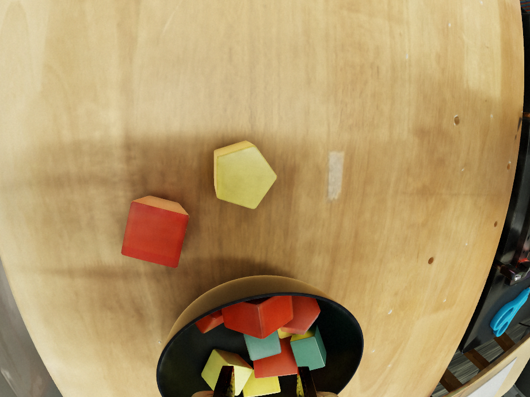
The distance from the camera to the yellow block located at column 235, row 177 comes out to 6.9in.
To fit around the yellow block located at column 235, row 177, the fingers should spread 1.5in.
